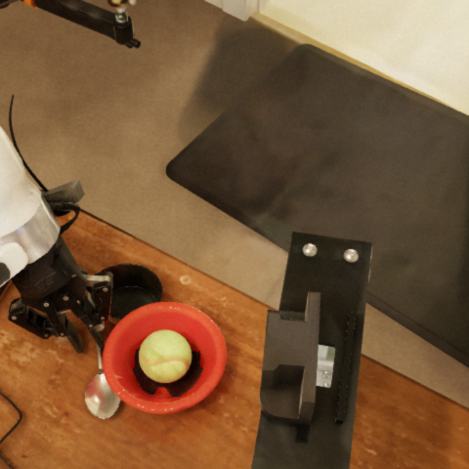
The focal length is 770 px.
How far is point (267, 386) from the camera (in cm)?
64.3
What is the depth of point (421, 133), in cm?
218.5
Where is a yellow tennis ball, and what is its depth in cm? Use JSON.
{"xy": [172, 356], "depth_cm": 90.7}
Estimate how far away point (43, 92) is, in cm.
236.8
